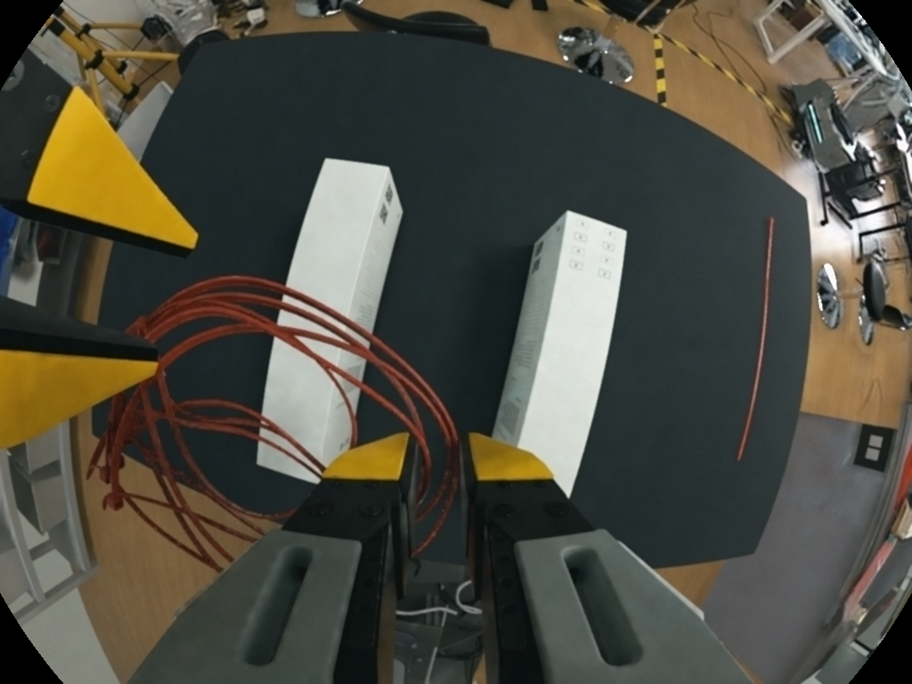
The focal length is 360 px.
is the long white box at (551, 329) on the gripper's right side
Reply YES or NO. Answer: YES
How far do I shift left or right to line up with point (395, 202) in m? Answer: left: 0.043
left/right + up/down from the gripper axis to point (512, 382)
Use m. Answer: right: 0.074; down: 0.053
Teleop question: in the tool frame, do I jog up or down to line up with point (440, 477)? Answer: down
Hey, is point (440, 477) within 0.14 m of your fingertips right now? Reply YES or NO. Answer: NO
